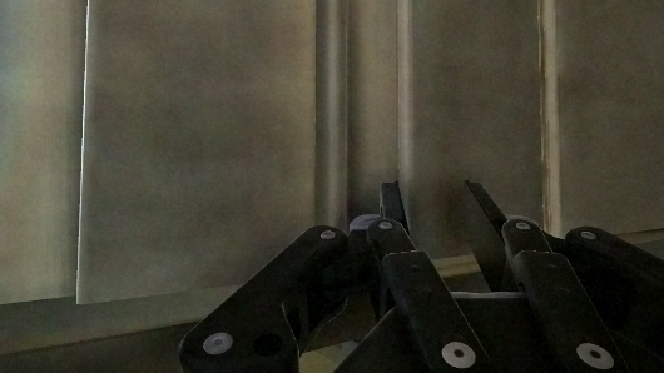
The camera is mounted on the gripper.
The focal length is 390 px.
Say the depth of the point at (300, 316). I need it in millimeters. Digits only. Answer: 105
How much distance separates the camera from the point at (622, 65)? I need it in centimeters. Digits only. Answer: 31.6
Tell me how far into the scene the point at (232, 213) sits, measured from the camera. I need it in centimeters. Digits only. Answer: 13.4
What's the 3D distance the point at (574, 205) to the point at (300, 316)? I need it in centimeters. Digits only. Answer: 24.1
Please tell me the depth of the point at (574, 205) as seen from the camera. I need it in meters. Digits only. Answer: 0.262
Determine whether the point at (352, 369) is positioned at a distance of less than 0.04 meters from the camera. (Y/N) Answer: N
